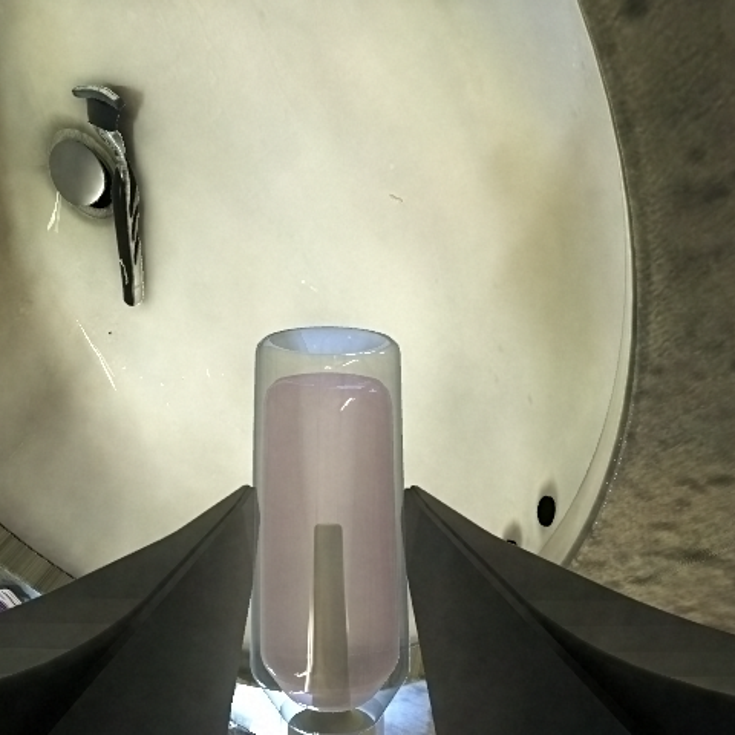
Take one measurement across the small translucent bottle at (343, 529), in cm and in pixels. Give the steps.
True span ≈ 3.0 cm
Opposite edges: (254, 529), (405, 529)
Span in the image = 405 − 254 = 151 px
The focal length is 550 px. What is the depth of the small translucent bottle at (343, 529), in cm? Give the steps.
Distance from the camera = focal length × true span / span in the image = 550 × 3.0 / 151 = 10.9 cm
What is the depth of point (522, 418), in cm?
22.8
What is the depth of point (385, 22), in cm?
19.4
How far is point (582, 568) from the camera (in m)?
0.163
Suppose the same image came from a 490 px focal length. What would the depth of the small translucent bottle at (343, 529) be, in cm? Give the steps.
Distance from the camera = focal length × true span / span in the image = 490 × 3.0 / 151 = 9.7 cm
